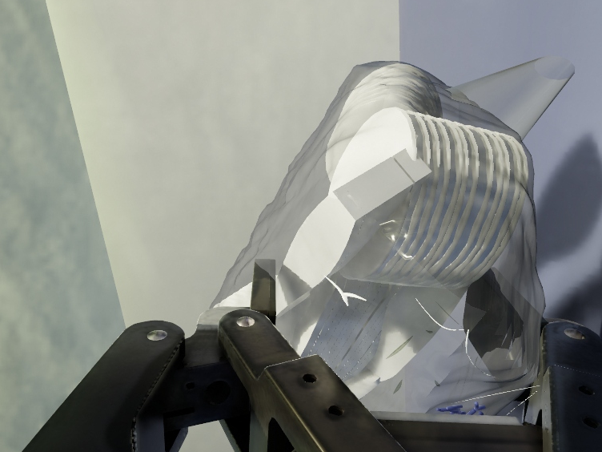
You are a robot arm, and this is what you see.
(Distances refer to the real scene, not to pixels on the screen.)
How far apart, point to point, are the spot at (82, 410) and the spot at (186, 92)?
Somewhere around 381 mm.
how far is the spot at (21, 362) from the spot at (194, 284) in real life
I'd say 217 mm.
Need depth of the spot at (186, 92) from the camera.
About 436 mm.
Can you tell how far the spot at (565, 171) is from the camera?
About 228 mm.
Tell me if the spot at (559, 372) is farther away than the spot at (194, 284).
no
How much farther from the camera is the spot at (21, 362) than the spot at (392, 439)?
Something like 215 mm.
